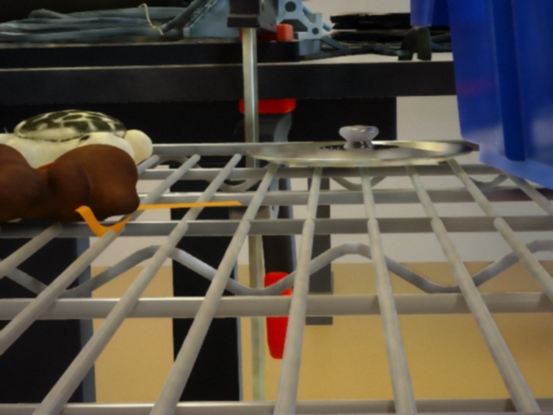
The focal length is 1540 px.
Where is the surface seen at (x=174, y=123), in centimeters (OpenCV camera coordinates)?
(-6.3, -5.2, 94.9)

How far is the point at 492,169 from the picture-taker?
0.695m

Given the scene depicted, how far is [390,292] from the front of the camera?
355 millimetres

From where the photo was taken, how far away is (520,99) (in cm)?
57.0

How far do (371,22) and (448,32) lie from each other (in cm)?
6.6

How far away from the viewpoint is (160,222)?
48.8 cm

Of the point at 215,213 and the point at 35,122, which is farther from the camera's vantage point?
the point at 215,213

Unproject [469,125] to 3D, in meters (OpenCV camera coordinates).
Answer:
(0.083, -0.035, 0.662)

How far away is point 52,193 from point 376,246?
0.365 ft

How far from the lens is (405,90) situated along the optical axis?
845 millimetres

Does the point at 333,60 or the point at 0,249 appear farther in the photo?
the point at 0,249

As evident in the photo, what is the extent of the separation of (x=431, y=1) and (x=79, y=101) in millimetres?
280

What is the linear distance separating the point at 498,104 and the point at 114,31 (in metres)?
0.448

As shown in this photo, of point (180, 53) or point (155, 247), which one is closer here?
point (155, 247)

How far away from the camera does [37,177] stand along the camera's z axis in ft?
1.529

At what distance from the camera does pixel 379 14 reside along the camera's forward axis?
1.137 metres

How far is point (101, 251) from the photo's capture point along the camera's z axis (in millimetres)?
439
